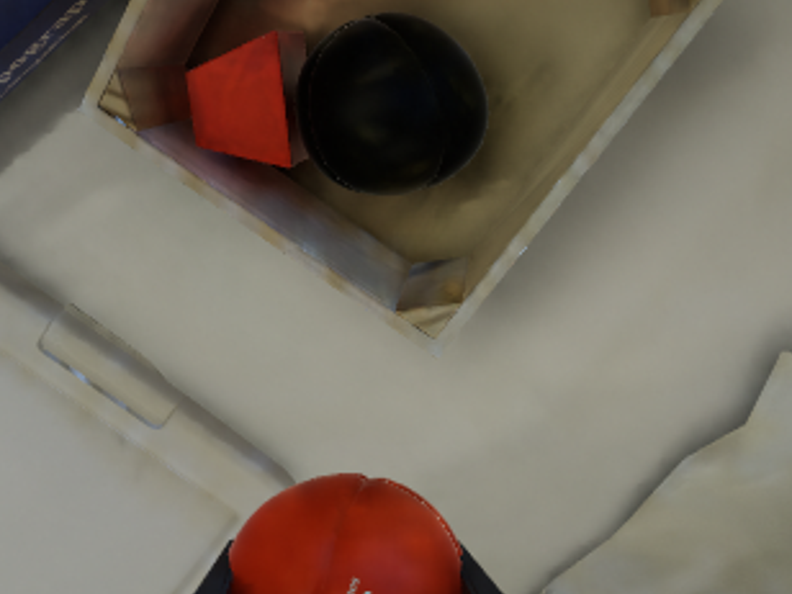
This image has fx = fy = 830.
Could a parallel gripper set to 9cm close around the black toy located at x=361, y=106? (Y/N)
Y
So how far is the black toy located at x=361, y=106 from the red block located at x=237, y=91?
4.2cm
